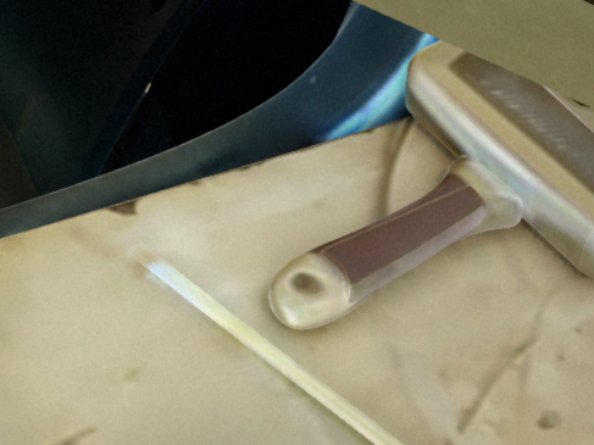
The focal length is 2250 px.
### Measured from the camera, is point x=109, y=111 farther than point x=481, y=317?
yes

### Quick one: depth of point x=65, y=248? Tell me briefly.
From the lens, point x=65, y=248 is about 28.5 in away.

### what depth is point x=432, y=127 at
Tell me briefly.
The distance between the lens and point x=432, y=127 is 30.3 in.

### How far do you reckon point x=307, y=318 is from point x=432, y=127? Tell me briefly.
Straight-line distance, point x=307, y=318 to point x=432, y=127: 4.0 in.

